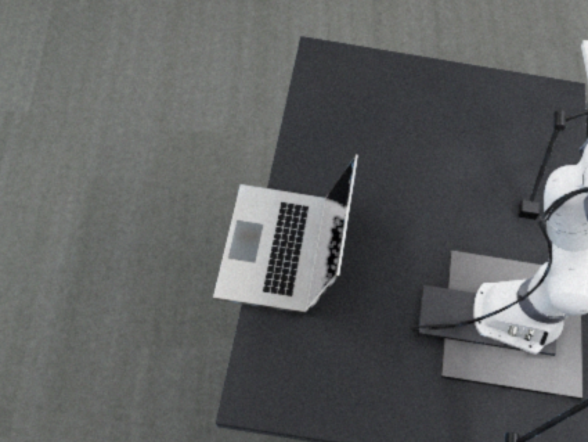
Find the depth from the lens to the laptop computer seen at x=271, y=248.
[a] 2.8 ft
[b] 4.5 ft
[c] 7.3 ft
c
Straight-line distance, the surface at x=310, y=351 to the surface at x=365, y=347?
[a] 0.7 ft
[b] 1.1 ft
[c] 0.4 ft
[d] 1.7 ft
c
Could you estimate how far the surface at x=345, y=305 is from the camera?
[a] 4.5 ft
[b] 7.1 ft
b
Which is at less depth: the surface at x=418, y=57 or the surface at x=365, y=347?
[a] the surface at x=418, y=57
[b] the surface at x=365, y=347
b
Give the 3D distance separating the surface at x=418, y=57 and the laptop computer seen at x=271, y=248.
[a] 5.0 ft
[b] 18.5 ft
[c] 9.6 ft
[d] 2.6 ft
d
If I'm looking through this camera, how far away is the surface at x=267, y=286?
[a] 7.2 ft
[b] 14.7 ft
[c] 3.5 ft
a
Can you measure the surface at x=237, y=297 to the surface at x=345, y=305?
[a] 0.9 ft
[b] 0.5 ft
a
